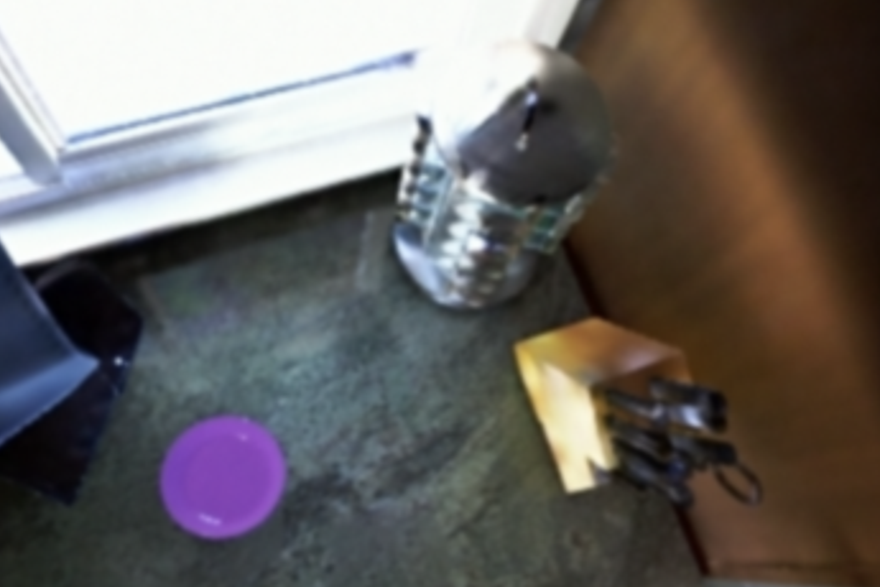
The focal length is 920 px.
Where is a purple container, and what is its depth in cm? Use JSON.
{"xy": [200, 468], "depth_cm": 97.7}
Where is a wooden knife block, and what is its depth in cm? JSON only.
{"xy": [582, 373], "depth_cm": 91.5}
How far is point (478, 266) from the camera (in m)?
0.91
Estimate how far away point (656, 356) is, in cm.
91.8
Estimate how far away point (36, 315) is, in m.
0.78
